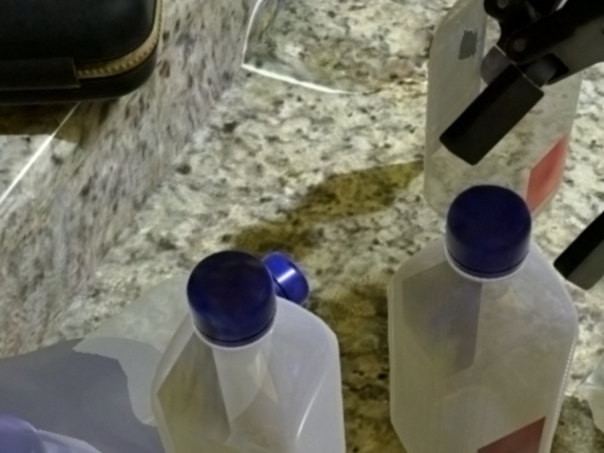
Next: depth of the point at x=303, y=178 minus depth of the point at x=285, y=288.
9.9 cm.
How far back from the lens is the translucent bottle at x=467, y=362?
42.2 cm.
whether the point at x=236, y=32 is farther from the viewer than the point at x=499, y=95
Yes.
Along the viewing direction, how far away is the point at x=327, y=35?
73.4 cm.
